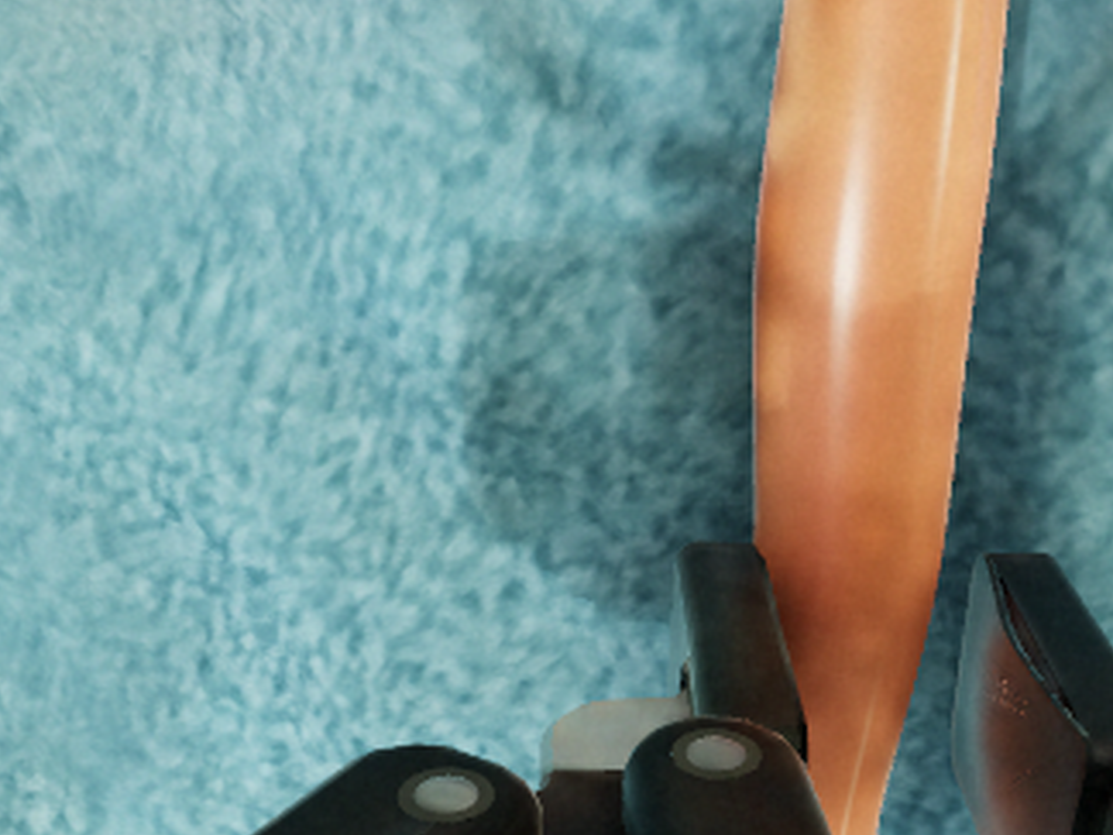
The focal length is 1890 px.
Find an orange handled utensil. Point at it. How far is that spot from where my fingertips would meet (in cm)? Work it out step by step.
Where the fingertips would meet: at (851, 645), depth ≈ 17.2 cm
Orange handled utensil: at (874, 228), depth ≈ 14.7 cm
Forward = object depth - fingertip depth = 14.7 - 17.2 = -2.5 cm
Right of the fingertips ≈ -0.4 cm
Down from the fingertips ≈ -3.3 cm
Straight-line distance = √(forward² + right² + down²) = √((-2.5)² + (-0.4)² + (-3.3)²) = 4.2 cm
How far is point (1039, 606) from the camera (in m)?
0.155
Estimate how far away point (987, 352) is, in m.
0.171
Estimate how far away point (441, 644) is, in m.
0.184
